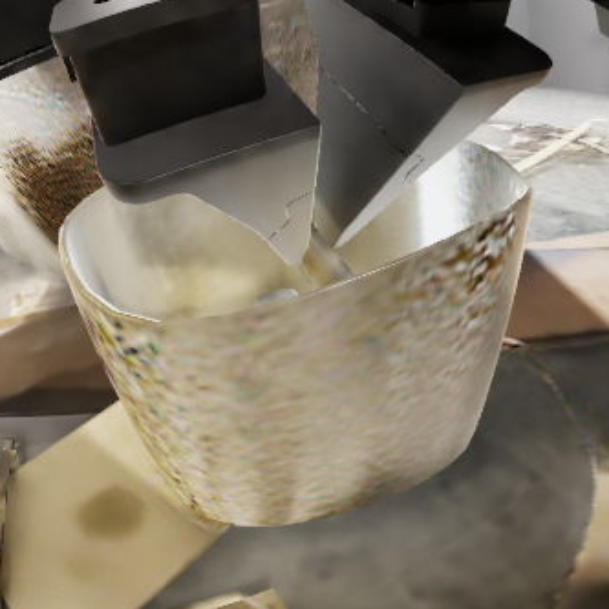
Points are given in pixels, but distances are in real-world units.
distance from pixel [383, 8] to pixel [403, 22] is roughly 0.3 inches
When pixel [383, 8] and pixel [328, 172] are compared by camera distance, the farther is pixel [328, 172].
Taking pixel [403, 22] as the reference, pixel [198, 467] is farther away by 0.9 inches.
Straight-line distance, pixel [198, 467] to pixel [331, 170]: 3.0 inches.
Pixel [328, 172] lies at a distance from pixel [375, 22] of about 1.7 inches.
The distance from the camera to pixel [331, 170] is 4.0 inches.
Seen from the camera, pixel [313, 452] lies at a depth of 3.2 inches.
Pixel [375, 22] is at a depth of 2.5 inches.
